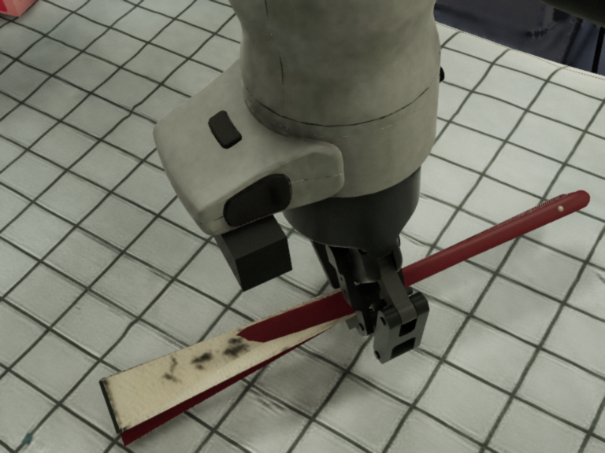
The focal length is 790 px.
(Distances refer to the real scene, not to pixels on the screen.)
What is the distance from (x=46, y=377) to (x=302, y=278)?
18.1 centimetres

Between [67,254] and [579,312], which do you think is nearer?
[579,312]

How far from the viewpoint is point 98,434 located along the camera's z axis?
489 mm

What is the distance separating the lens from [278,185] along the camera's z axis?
0.338 m

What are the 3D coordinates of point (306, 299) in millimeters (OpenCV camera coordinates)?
(2, 49, 539)

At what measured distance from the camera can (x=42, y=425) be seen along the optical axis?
0.495 metres

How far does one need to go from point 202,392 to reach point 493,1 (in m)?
0.616

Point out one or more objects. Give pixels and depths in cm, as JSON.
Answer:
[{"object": "folding fan", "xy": [129, 394], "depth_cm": 45.4}]

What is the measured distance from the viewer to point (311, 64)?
30.4cm

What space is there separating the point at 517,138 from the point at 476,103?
48 millimetres

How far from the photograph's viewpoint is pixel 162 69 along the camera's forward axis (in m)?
0.702

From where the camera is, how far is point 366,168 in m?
0.344

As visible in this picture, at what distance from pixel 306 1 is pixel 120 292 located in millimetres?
332

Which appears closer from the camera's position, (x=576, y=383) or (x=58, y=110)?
(x=576, y=383)

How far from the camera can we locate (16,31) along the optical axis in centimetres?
75.4

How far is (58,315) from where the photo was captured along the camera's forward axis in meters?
0.549

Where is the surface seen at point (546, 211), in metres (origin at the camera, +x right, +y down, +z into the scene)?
(0.154, -0.010, 0.502)

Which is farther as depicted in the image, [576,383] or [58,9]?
[58,9]
